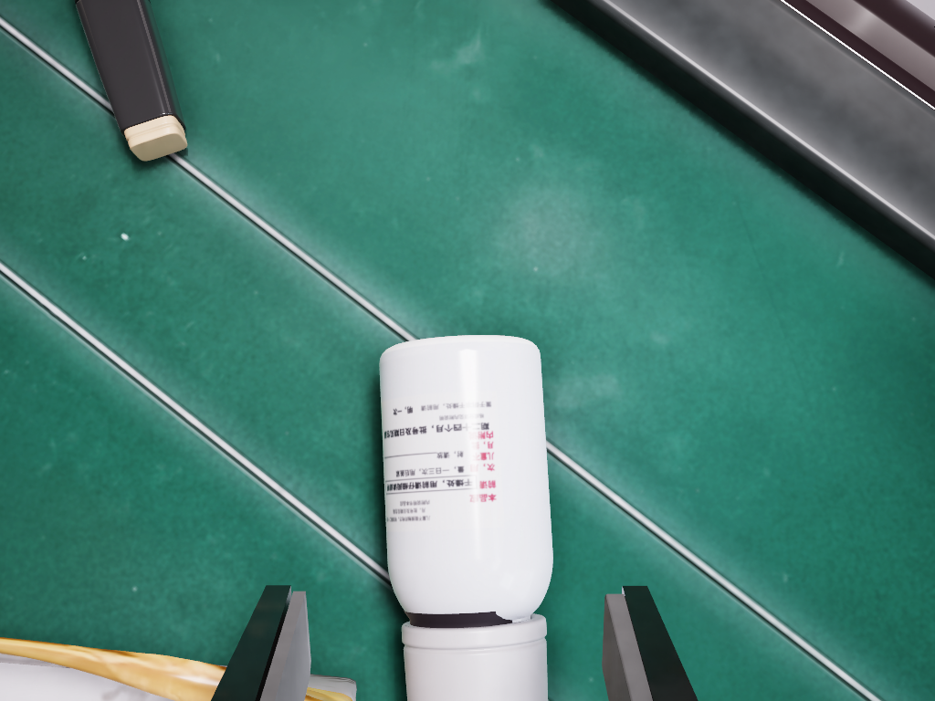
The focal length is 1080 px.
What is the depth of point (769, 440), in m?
0.251
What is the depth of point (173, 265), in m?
0.257
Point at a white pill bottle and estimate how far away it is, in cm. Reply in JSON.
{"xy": [456, 549], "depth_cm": 21.3}
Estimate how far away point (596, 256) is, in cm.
25.7
